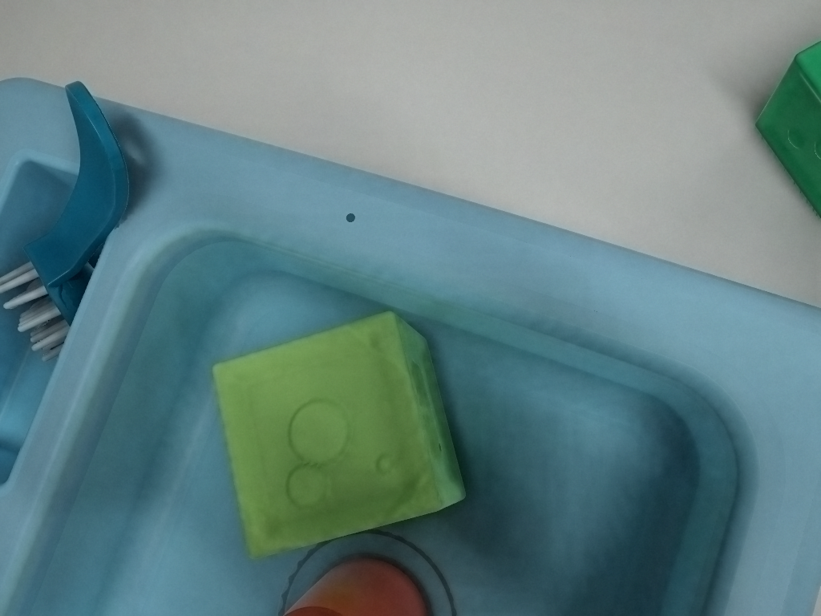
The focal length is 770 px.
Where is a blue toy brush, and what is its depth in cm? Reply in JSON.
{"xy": [70, 241], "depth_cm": 22.5}
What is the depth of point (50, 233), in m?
0.23
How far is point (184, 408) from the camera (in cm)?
26.3
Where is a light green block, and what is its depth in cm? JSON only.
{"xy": [329, 419], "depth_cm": 20.5}
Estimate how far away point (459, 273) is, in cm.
19.6
